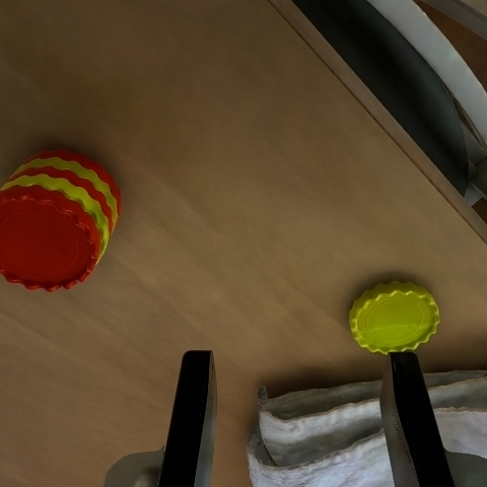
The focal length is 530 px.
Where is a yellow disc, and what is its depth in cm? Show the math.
Position in the image: (380, 329)
Edges: (350, 323), (438, 310)
Size in the image = sqrt((438 - 350)^2 + (323 - 310)^2) = 89 px
Physical size: about 3.2 cm
Depth = focal length * physical size / size in the image = 530 * 3.2 / 89 = 19.1 cm
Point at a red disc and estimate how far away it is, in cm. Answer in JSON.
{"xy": [68, 249], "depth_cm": 14.4}
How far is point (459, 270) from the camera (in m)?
0.187
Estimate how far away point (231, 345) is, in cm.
20.8
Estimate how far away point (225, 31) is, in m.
0.137
